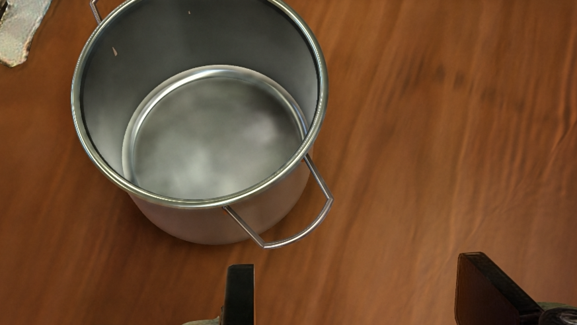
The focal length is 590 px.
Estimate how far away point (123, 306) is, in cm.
26.1
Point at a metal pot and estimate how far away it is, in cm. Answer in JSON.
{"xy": [205, 143], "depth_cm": 28.4}
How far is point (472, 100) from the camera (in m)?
0.290
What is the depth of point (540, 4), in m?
0.307
